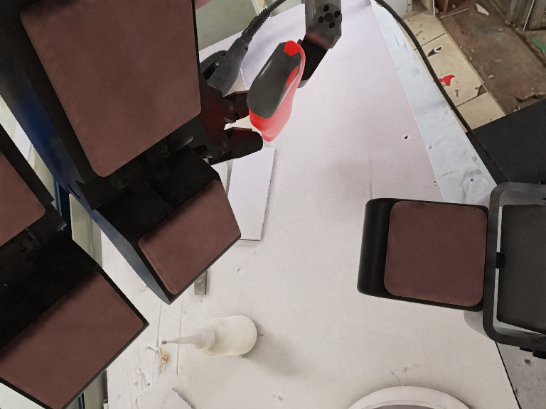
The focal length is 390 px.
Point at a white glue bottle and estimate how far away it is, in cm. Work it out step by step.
Location: (242, 336)
Edge pixels: (226, 318), (229, 354)
Size in pixels = √((229 − 226)² + (354 − 318)²) = 36 px
Real size ≈ 3.4 cm
Depth = focal length × real size / size in pixels = 390 × 3.4 / 36 = 36.8 cm
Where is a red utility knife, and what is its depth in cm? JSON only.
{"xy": [266, 124], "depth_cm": 24.8}
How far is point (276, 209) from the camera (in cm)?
43.4
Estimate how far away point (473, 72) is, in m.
1.468
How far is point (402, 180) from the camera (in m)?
0.391
